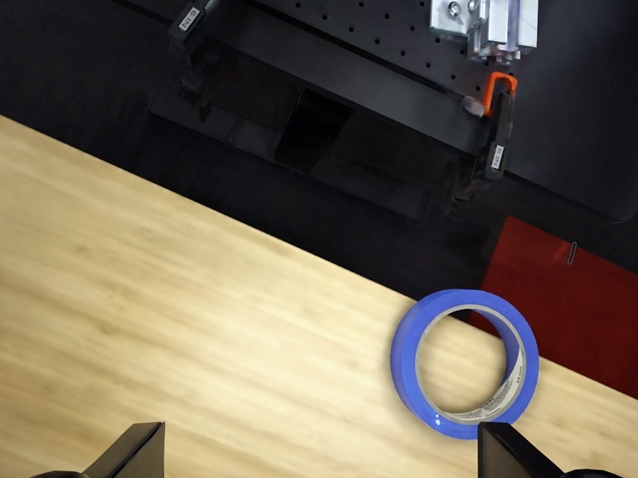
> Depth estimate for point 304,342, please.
Estimated at 40.0 cm.
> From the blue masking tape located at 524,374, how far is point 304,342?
The distance is about 15.6 cm.
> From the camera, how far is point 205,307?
The camera is 39.0 cm from point 205,307.
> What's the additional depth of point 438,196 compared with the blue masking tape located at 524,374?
It's 90.0 cm farther away.
